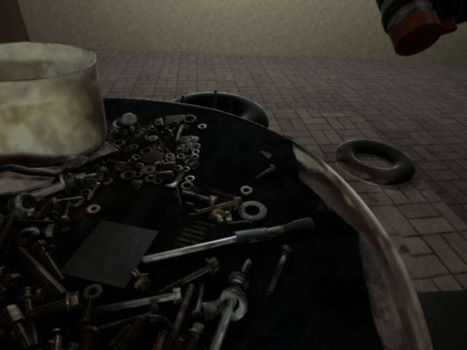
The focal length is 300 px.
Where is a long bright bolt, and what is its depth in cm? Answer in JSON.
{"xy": [178, 295], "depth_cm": 21.2}
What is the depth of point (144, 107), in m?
0.466
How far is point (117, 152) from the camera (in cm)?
37.7
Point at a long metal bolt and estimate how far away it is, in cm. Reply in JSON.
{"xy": [231, 292], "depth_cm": 20.9}
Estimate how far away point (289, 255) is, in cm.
25.4
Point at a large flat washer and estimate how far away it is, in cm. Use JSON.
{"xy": [242, 207], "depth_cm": 30.1}
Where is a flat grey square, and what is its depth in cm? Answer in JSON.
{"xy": [114, 243], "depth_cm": 25.8}
